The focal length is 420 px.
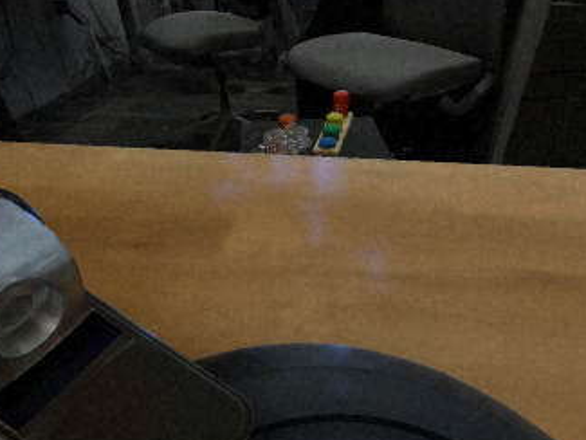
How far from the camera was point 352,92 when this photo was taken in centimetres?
124.5

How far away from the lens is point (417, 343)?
0.189 m

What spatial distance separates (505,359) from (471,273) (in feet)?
0.194

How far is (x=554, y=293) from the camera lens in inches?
8.43

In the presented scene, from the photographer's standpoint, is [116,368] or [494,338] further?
[494,338]

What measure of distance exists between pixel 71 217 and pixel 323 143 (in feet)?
2.248

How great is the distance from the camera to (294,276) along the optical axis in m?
0.232

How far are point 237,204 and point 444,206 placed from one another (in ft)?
0.456

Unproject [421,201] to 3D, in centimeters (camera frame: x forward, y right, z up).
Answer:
(29.3, 8.6, 0.9)

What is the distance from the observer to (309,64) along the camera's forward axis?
1.368 meters

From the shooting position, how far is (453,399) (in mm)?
78

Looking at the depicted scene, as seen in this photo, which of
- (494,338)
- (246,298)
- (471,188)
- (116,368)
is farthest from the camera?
(471,188)

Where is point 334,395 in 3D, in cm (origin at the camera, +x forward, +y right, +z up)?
(7.5, 0.8, -3.4)

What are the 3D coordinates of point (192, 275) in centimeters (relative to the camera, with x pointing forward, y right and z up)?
(23.6, -5.7, -3.4)

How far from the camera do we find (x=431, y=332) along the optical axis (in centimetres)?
19.4

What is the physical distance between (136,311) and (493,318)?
0.179 meters

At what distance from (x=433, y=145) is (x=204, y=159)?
5.334ft

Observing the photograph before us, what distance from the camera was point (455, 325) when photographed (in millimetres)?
198

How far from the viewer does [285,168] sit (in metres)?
0.340

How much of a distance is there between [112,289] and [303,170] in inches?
6.65

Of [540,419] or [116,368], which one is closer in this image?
[116,368]

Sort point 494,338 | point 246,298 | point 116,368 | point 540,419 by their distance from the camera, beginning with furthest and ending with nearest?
1. point 246,298
2. point 494,338
3. point 540,419
4. point 116,368
